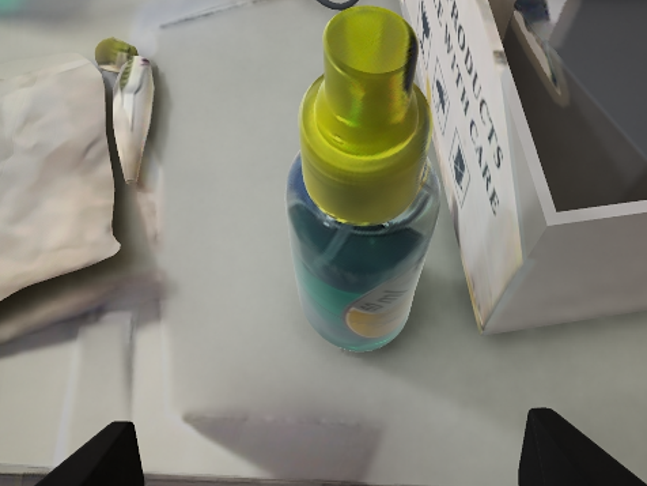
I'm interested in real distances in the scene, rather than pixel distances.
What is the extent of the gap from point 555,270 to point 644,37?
0.072m

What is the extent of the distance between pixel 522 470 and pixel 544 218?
3.21 inches

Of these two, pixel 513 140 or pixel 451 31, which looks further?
pixel 451 31

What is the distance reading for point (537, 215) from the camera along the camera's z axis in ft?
0.557

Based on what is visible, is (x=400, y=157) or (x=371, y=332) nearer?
(x=400, y=157)

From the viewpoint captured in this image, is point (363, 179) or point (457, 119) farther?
point (457, 119)

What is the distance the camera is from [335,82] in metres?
0.122

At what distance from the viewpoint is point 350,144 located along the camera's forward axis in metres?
0.133

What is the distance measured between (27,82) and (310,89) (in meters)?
0.202

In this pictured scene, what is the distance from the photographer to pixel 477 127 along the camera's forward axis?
0.687 ft

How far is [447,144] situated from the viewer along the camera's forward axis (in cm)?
25.7

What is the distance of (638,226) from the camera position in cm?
17.3

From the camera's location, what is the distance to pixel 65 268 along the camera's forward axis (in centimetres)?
24.8

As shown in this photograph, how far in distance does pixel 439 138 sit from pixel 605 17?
8.6 centimetres

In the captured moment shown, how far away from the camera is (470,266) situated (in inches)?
9.84

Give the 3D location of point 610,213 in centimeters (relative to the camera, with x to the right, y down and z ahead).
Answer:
(7.0, -0.7, 16.5)

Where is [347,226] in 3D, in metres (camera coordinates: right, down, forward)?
(0.006, -0.004, 0.171)
